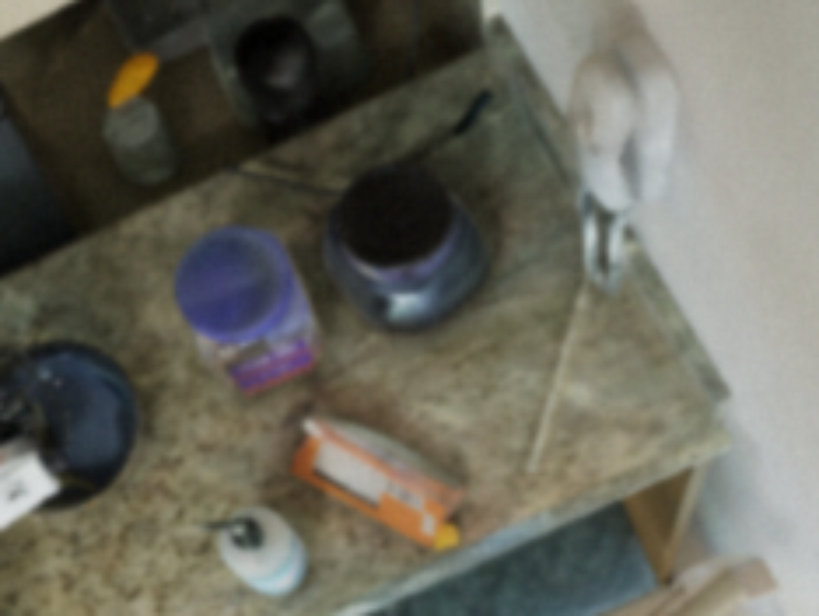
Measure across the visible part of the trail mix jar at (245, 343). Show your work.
Physical size ≈ 11.7 cm
Edges: (206, 363), (314, 309)
Apparent size = sqrt((314 - 206)^2 + (363 - 309)^2) = 121 px
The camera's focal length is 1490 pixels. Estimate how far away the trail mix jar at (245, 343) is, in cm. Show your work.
Depth = focal length * physical size / apparent size = 1490 * 11.7 / 121 = 144.1 cm
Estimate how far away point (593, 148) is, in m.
1.137
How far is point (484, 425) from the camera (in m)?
1.495
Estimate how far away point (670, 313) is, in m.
1.390
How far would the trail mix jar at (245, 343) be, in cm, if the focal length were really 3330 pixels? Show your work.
Depth = focal length * physical size / apparent size = 3330 * 11.7 / 121 = 322.0 cm
